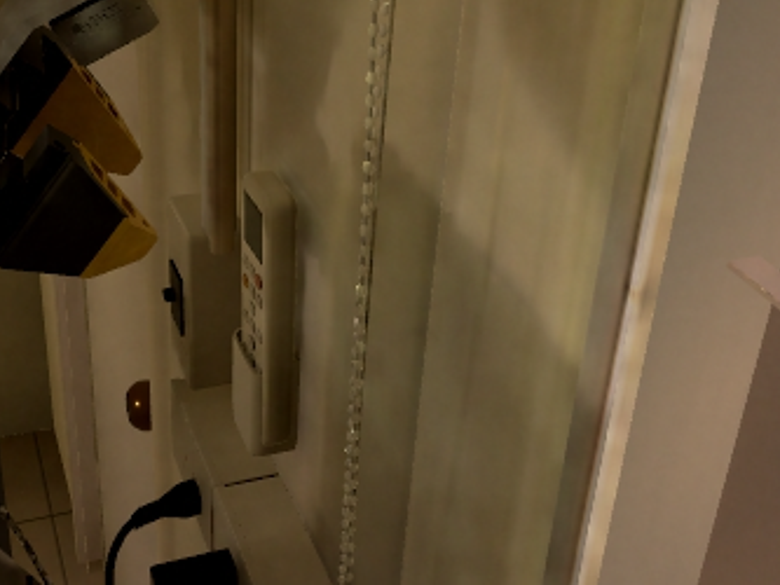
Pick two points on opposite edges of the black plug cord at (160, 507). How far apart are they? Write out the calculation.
Physical span ≈ 4.6 cm
Edge pixels: (133, 517), (201, 494)
Span in the image = sqrt((201 - 133)^2 + (517 - 494)^2) = 72 px
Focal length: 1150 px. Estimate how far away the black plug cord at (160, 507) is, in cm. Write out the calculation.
Distance from the camera = focal length * physical span / span in the image = 1150 * 4.6 / 72 = 73.5 cm
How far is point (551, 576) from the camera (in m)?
0.382
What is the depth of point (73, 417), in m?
2.147
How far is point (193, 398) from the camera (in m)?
0.810
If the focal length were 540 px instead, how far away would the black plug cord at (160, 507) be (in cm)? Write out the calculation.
Distance from the camera = focal length * physical span / span in the image = 540 * 4.6 / 72 = 34.5 cm
